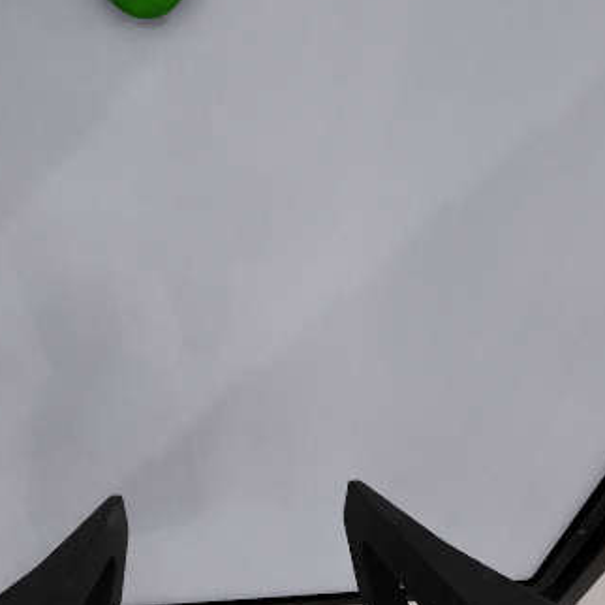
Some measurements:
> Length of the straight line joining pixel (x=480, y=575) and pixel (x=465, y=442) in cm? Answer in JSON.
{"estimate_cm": 20.8}
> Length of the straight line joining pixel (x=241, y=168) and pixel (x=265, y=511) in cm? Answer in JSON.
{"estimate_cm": 20.0}
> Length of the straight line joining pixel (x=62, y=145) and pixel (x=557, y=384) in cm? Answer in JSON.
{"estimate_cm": 26.2}
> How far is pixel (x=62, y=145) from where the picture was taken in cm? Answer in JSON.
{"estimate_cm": 15.2}
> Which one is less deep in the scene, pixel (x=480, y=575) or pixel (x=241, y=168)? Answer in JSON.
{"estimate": "pixel (x=480, y=575)"}
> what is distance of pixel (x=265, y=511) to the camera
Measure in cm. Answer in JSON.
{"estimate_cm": 24.7}
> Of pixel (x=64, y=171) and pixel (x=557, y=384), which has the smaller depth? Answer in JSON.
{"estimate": "pixel (x=64, y=171)"}
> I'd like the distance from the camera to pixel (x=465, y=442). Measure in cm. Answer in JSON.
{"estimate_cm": 25.7}
